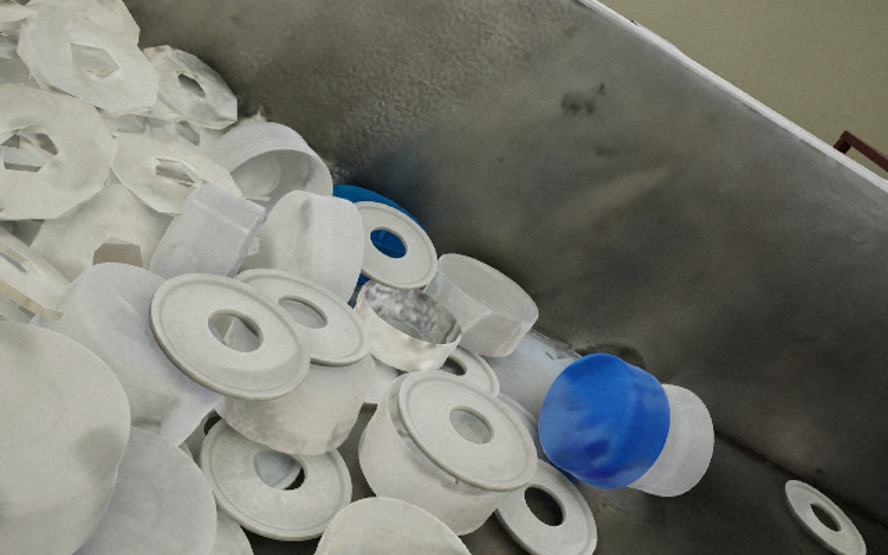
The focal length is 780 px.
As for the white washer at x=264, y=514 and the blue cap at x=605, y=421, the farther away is the blue cap.
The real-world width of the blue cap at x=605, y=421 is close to 0.06 m.
